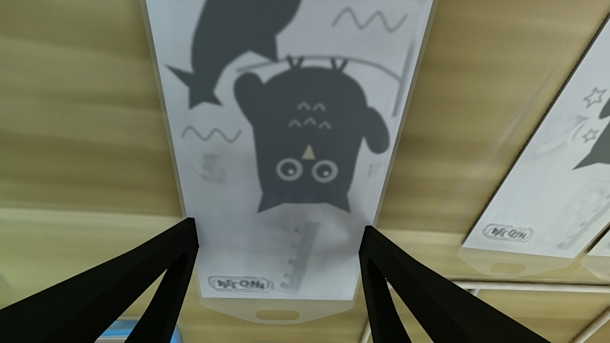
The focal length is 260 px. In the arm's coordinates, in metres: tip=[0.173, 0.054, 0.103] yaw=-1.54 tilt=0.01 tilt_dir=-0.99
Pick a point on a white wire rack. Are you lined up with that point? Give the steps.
White wire rack: at (542, 287)
Going straight down, the gripper lands at: (283, 198)
Offset right in the picture ≈ 0.180 m
Offset up in the picture ≈ -0.061 m
Picture right, in the arm's axes = (cos(yaw), sin(yaw)) = (cos(-1.54), sin(-1.54)) = (0.031, -1.000)
Picture up, in the arm's axes = (-sin(yaw), cos(yaw)) = (1.000, 0.031)
Move = offset right · picture right + offset up · picture up = 0.180 · (0.031, -1.000) + (-0.061) · (1.000, 0.031) = (-0.055, -0.182) m
Target = tip + move = (0.173, 0.054) + (-0.055, -0.182) = (0.118, -0.128) m
Length of the move = √((-0.055)² + (-0.182)²) = 0.190 m
Lined up (within 0.02 m)? 0.190 ≥ 0.02, so no
